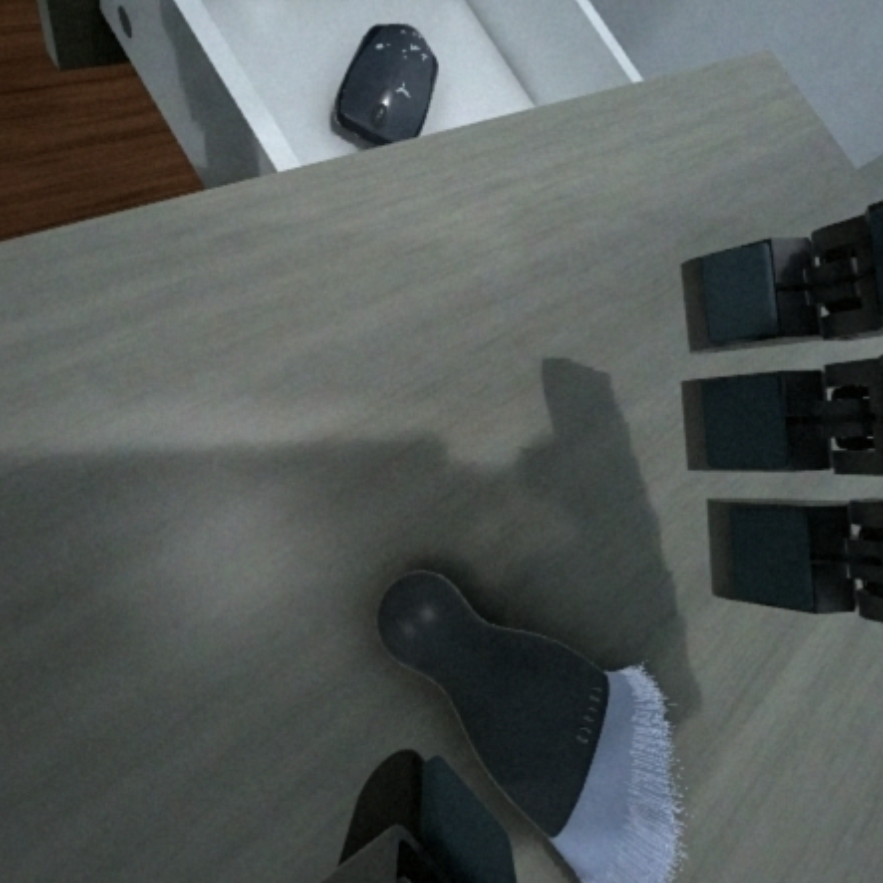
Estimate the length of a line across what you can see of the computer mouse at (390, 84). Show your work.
Real size ≈ 5.3 cm
Edge pixels: (349, 66), (430, 102)
Size in the image = √((430 - 349)² + (102 - 66)²) = 89 px
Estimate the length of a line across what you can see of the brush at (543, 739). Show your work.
Real size ≈ 5.1 cm
Edge pixels: (494, 781), (632, 665)
Size in the image = √((632 - 494)² + (781 - 665)²) = 180 px
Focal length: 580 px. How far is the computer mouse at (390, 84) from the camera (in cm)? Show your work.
Depth = focal length · real size / size in the image = 580 · 5.3 / 89 = 34.5 cm
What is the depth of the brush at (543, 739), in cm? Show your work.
Depth = focal length · real size / size in the image = 580 · 5.1 / 180 = 16.4 cm
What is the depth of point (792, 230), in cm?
30.5
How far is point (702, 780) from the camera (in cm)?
17.9
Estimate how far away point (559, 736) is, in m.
0.150
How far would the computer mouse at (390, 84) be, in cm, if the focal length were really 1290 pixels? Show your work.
Depth = focal length · real size / size in the image = 1290 · 5.3 / 89 = 76.8 cm
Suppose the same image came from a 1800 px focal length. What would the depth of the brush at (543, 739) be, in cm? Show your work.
Depth = focal length · real size / size in the image = 1800 · 5.1 / 180 = 51.0 cm
